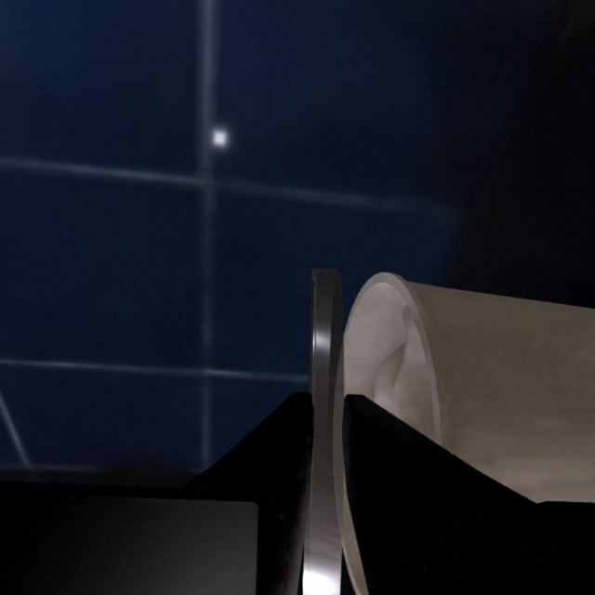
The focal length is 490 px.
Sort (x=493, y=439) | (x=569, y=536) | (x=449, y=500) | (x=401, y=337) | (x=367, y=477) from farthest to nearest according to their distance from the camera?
(x=401, y=337), (x=493, y=439), (x=367, y=477), (x=449, y=500), (x=569, y=536)

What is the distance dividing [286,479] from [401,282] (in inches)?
3.70

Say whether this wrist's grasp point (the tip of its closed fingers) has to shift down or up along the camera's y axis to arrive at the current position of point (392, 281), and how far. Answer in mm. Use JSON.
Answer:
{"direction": "up", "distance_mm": 32}

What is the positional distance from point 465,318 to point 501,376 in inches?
0.77

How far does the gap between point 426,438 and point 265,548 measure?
4.8cm

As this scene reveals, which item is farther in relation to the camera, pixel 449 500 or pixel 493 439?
pixel 493 439

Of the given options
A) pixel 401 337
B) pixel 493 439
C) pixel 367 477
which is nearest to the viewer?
pixel 367 477

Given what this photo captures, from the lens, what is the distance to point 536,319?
147 mm

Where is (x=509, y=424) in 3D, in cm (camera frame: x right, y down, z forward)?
(5.3, 3.1, 12.1)

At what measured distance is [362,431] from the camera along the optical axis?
0.088 meters

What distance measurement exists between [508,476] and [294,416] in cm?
6.3

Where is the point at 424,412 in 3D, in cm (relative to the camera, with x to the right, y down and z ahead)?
(5.0, 4.5, 19.1)

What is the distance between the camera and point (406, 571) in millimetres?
66

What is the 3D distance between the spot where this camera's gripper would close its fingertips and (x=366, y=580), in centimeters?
3.5

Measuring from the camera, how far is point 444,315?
0.137 meters

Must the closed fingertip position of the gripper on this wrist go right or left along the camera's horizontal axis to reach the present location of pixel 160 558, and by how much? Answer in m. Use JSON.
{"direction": "left", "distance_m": 0.016}

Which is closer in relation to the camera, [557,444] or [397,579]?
[397,579]

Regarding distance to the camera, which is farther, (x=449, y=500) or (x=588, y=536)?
(x=449, y=500)

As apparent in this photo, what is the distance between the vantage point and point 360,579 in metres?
0.172

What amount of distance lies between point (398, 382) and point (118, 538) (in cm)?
17.0

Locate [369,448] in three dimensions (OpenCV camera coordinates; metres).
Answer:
(0.012, 0.026, 0.083)

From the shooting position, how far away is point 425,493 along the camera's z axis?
62 mm

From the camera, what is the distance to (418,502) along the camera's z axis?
0.062 meters

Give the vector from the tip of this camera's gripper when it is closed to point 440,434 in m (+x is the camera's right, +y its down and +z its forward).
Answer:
(0.027, 0.005, 0.004)

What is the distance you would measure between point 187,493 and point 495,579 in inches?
1.17

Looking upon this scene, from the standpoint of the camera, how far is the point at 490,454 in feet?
0.386

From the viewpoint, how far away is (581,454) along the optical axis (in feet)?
0.404
